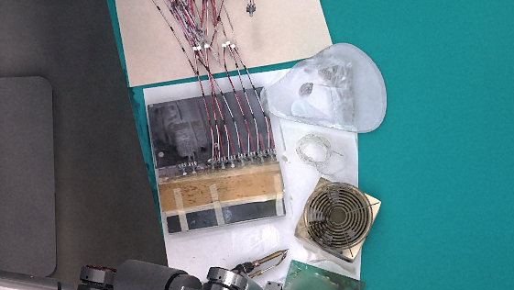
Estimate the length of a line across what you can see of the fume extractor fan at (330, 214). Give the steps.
Real span: about 12.0 cm
Edges: (306, 202), (368, 233)
Apparent span = sqrt((368 - 306)^2 + (233 - 202)^2) = 69 px
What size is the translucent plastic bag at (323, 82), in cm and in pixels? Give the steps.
Real span: about 18.4 cm
Edges: (284, 75), (386, 94)
Apparent span = sqrt((386 - 284)^2 + (94 - 75)^2) = 104 px
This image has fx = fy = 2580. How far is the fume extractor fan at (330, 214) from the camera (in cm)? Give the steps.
Depth = focal length * real span / apparent span = 2580 * 12.0 / 69 = 448.7 cm
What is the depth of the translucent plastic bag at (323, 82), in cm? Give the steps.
Depth = focal length * real span / apparent span = 2580 * 18.4 / 104 = 456.5 cm
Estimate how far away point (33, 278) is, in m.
4.110
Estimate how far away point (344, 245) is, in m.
4.441
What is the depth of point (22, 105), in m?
5.279
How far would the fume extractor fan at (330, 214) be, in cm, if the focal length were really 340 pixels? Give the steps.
Depth = focal length * real span / apparent span = 340 * 12.0 / 69 = 59.1 cm
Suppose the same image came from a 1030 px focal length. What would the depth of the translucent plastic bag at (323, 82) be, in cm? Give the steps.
Depth = focal length * real span / apparent span = 1030 * 18.4 / 104 = 182.2 cm
